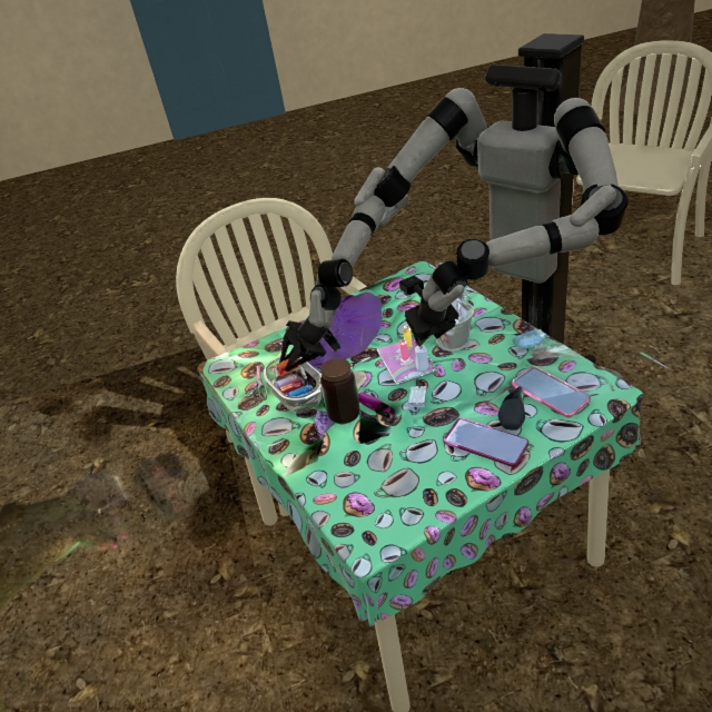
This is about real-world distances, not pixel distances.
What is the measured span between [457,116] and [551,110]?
23.2 cm

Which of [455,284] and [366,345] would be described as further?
[366,345]

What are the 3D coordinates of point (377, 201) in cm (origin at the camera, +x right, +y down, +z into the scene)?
(5.2, -37.2, 162.1)

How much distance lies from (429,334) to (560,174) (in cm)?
53.2

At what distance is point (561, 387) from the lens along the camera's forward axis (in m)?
1.508

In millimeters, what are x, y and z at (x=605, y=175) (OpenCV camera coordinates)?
(505, -365, 1357)

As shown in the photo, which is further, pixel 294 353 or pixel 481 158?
pixel 481 158

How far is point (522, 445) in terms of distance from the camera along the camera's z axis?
4.559 ft

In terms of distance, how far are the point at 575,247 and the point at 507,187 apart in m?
0.435

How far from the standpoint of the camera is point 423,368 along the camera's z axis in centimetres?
161.3

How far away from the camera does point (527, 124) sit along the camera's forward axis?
159.5 cm

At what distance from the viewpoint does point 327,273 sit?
1513mm

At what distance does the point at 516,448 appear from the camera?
138.5cm

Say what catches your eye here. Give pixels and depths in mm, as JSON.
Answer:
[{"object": "phone", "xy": [556, 394], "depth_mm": 1493}, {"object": "dark brown jar", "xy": [345, 396], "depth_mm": 1469}]

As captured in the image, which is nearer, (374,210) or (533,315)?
(374,210)

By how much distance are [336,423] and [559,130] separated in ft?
2.663

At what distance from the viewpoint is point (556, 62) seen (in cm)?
156.5

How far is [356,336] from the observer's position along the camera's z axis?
177.9cm
